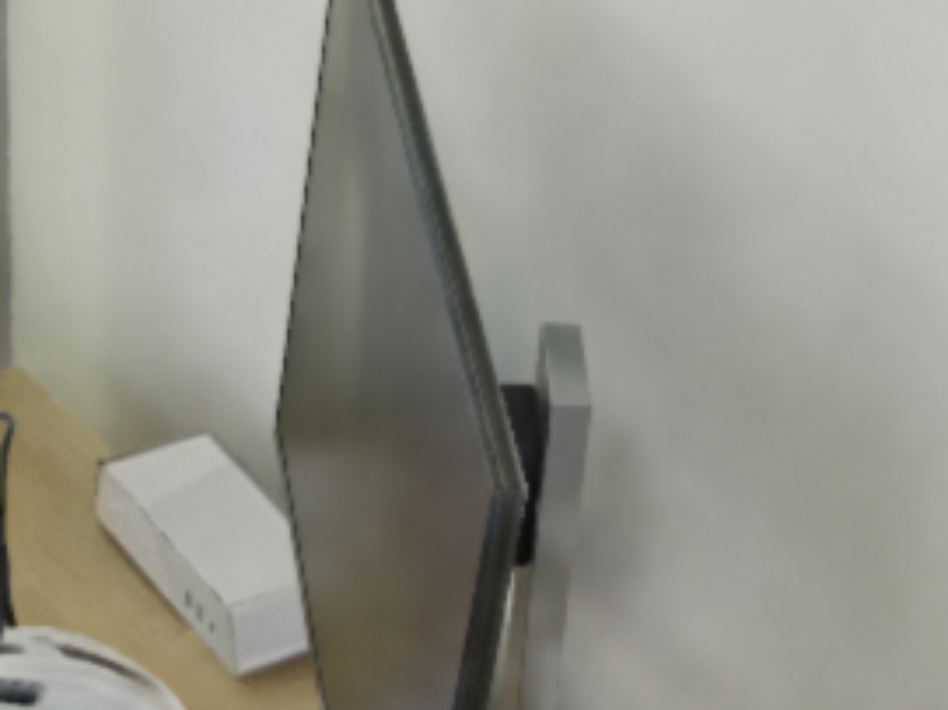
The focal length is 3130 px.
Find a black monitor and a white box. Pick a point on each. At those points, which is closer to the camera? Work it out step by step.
Black monitor: at (421, 606), depth ≈ 141.0 cm
White box: at (225, 596), depth ≈ 192.3 cm
Compare the depths: 141.0 < 192.3
Closer: black monitor
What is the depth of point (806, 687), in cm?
173.2
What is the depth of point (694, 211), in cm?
166.0
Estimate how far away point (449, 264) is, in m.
1.386
